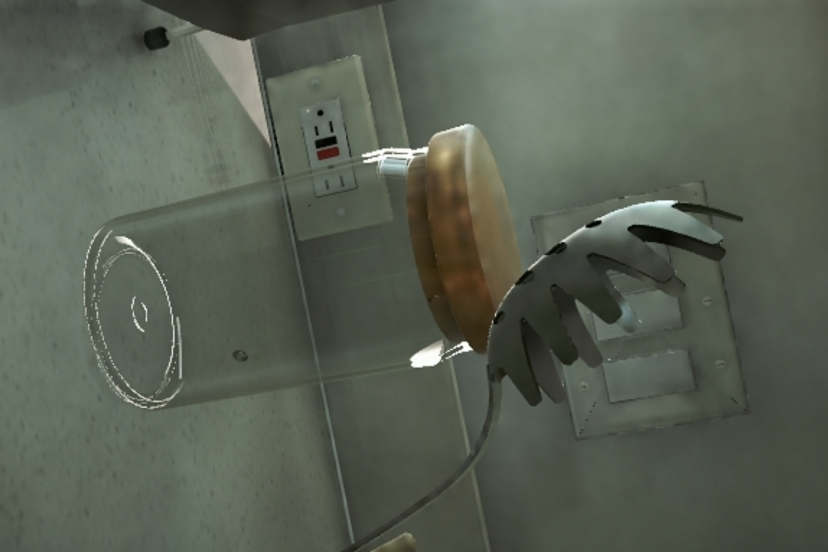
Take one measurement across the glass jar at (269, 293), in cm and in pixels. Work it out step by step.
Actual span ≈ 10.6 cm
Endpoints: (246, 184), (290, 387)
Span in pixels = √((290 − 246)² + (387 − 184)²) = 208 px
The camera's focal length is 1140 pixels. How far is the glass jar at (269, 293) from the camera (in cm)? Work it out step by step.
Depth = focal length × actual span ÷ span in pixels = 1140 × 10.6 ÷ 208 = 58.1 cm
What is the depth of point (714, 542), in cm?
82.6
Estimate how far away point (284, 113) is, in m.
0.886
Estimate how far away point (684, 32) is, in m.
0.815
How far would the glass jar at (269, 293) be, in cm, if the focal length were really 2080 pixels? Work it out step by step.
Depth = focal length × actual span ÷ span in pixels = 2080 × 10.6 ÷ 208 = 106.0 cm
